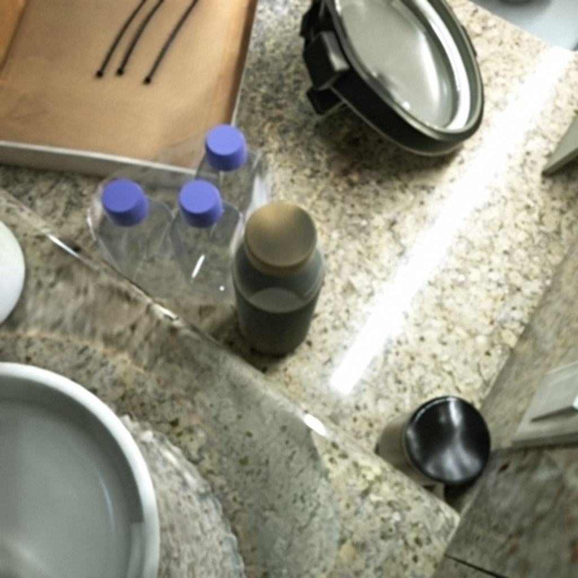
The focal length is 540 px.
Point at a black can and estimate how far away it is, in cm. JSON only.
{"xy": [463, 447], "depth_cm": 45.7}
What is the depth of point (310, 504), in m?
0.434
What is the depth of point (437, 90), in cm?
70.0
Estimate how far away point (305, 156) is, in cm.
68.0
